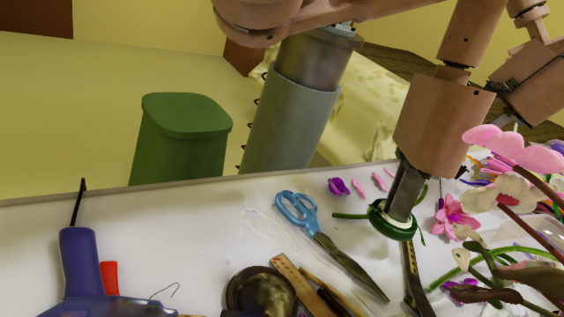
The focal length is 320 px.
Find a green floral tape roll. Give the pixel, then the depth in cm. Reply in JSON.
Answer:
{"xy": [395, 232], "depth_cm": 40.8}

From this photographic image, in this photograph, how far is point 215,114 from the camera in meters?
1.239

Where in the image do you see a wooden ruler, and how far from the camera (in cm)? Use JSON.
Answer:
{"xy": [305, 291], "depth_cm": 35.4}

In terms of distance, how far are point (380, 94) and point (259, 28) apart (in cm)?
130.0

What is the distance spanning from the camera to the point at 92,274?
0.921 ft

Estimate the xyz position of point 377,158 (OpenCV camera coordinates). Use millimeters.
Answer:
(436, -2, 1457)

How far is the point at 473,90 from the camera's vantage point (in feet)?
0.995

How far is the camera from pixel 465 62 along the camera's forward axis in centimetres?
34.4

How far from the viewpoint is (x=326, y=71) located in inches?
26.09

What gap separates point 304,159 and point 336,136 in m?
0.845

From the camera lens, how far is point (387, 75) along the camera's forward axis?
4.931ft

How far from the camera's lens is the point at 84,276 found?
0.276m

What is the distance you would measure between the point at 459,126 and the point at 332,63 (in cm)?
38.4

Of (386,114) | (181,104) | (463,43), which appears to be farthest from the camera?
(386,114)

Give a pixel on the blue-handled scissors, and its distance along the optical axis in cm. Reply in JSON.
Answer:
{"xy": [357, 271], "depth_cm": 39.5}

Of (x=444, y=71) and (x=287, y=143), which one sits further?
(x=287, y=143)

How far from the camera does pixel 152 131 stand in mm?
1119

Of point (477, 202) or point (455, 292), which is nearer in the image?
point (455, 292)

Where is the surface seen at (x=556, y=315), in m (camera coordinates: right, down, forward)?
(0.232, 0.133, 0.270)

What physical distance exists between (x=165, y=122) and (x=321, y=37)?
26.64 inches
